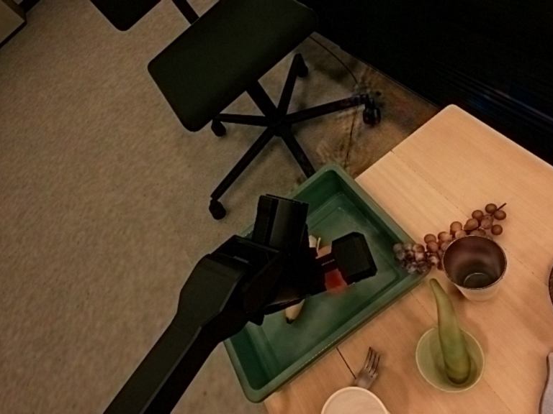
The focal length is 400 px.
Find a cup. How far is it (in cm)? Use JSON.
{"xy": [481, 282], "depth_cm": 58.7}
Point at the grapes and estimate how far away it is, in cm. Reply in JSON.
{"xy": [435, 250], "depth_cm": 55.8}
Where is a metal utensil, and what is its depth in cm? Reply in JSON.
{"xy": [365, 383], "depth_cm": 59.1}
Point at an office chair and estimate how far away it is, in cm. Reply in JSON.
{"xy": [245, 38], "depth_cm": 112.9}
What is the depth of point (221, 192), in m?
1.472
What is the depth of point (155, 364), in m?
0.365
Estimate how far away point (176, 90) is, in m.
1.162
